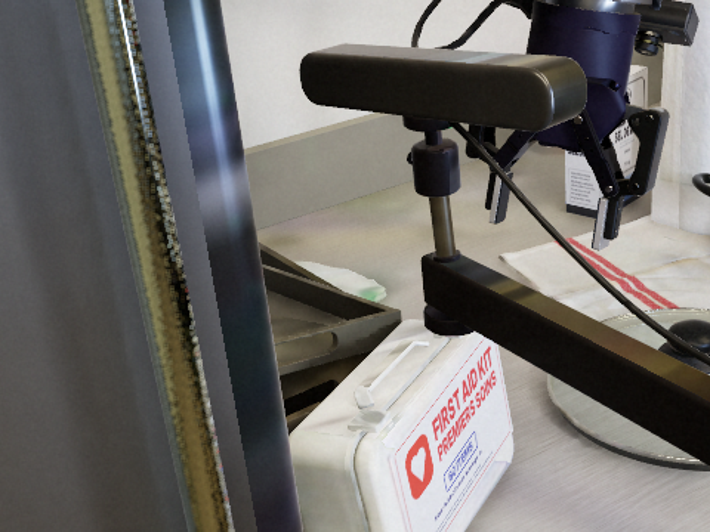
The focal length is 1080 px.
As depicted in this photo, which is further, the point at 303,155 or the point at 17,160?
the point at 303,155

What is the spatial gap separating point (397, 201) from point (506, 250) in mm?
216

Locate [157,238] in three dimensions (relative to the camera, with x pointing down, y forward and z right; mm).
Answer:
(-10, 393, -72)

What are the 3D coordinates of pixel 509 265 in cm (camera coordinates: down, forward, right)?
(-0.1, 117.2, 16.8)

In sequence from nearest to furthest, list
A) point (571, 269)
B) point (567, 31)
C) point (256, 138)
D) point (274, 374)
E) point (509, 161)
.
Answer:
point (274, 374) < point (567, 31) < point (509, 161) < point (571, 269) < point (256, 138)

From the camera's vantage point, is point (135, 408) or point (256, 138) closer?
point (135, 408)

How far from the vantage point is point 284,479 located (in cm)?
50.5

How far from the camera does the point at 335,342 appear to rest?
2.713 feet

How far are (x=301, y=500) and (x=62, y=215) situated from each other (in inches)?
14.00

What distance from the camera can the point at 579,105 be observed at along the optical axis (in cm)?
49.6

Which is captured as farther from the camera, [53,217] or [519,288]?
[519,288]

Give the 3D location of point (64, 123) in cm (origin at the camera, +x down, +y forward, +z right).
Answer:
(-5.3, 39.7, -10.7)

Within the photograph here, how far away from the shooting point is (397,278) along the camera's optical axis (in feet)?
3.863

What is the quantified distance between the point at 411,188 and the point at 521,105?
931 millimetres

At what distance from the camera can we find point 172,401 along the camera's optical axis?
16.55 inches

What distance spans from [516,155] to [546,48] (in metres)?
0.089

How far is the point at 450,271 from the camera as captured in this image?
0.570 metres

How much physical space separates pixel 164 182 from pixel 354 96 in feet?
0.670

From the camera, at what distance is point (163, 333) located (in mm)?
408

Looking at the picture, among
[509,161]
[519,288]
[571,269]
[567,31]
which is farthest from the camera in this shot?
[571,269]

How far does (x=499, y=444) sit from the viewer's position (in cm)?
81.8

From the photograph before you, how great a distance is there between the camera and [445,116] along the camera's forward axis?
0.529 m

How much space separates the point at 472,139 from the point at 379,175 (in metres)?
0.882
